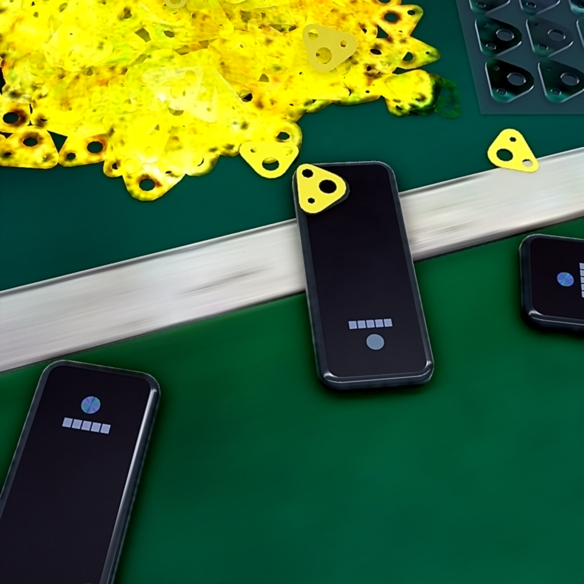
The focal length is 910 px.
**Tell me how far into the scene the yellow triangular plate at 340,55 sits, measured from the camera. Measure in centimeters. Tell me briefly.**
It's 44.9 cm away.

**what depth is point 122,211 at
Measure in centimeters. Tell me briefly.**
That's 40.7 cm.

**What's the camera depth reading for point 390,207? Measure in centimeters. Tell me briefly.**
Depth: 40.6 cm.

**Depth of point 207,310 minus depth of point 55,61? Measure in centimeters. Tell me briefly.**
Approximately -5.9 cm.

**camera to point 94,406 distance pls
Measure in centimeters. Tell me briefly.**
Depth: 34.8 cm.

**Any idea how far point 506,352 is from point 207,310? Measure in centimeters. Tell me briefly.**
They're about 12.7 cm apart.

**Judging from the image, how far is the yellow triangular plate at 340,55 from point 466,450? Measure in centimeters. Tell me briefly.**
Approximately 20.6 cm.

